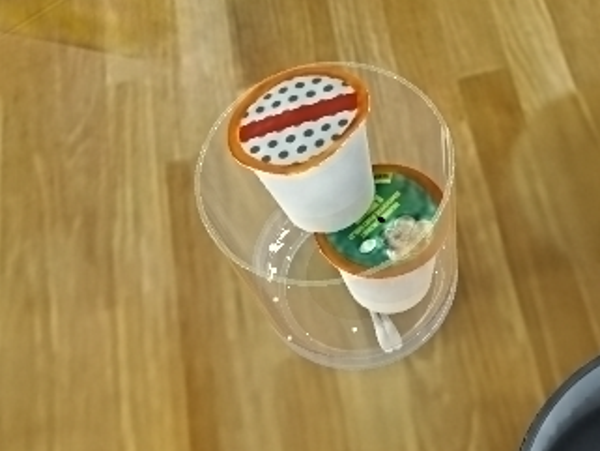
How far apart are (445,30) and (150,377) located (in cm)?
21.9

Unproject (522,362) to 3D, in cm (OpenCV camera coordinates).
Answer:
(9.1, 5.6, 34.9)

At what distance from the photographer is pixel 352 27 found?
44.9cm

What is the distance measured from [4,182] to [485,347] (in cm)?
24.5

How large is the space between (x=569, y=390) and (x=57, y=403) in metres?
0.215

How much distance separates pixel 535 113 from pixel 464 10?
2.88 inches

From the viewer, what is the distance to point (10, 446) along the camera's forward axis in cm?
37.7

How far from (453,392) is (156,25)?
9.97 inches

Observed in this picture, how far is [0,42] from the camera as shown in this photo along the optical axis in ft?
1.602

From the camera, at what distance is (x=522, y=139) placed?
15.69 inches

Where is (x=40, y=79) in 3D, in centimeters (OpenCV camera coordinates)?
(-13.2, -7.5, 47.0)

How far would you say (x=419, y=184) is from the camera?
32.8 cm

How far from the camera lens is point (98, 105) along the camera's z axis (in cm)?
45.5

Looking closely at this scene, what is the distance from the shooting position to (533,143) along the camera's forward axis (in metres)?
0.396

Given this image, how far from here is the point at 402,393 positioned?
1.159 feet

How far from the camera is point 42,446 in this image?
374 mm

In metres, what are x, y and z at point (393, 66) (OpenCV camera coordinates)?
(0.047, -0.079, 0.432)
